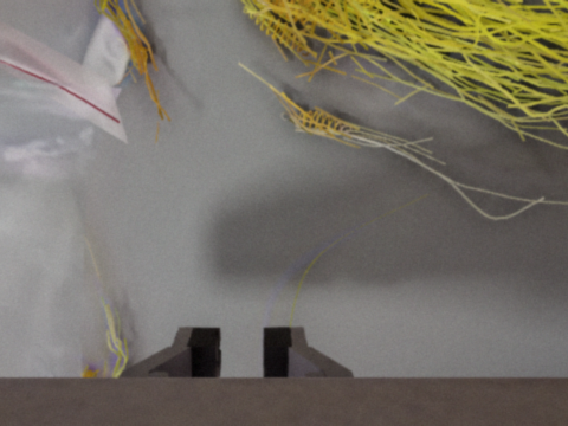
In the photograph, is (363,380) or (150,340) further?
(150,340)

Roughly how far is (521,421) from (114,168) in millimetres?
173

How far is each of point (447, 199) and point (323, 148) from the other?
0.061 meters

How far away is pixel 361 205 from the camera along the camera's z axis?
8.26 inches

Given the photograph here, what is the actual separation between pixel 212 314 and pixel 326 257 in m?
0.060

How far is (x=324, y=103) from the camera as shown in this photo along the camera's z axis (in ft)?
0.654

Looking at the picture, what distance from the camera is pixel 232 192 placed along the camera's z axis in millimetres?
205

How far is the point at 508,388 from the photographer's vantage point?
4.45 inches

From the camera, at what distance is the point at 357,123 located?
20.2cm

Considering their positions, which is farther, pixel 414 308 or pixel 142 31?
pixel 414 308

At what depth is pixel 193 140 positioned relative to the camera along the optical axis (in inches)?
7.85

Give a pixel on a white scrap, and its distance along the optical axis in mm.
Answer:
(107, 46), 185 mm

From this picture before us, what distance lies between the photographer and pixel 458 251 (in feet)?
0.712

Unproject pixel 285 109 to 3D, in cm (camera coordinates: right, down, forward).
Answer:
(0.1, -4.5, 19.9)

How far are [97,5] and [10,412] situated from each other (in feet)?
0.515

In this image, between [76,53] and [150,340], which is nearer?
[76,53]

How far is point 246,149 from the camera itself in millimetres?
202

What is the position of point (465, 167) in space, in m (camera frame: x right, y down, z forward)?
(0.080, -0.020, 0.209)
